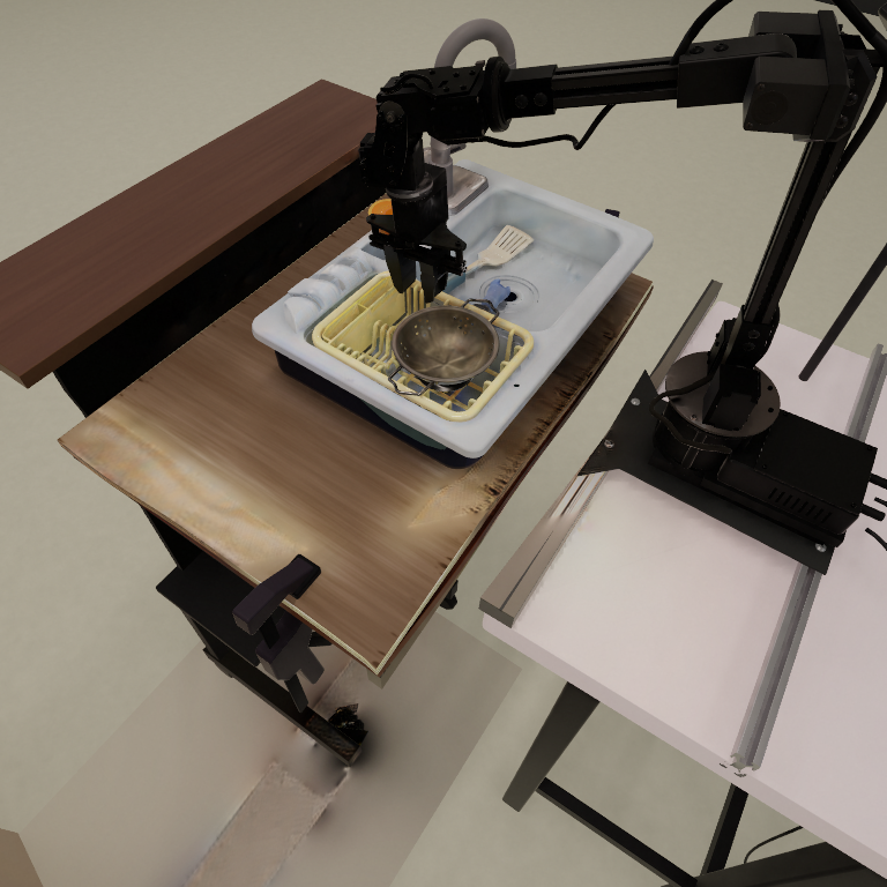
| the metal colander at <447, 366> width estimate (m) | 0.100 |
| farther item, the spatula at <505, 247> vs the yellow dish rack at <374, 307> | spatula |
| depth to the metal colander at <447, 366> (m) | 0.648 |
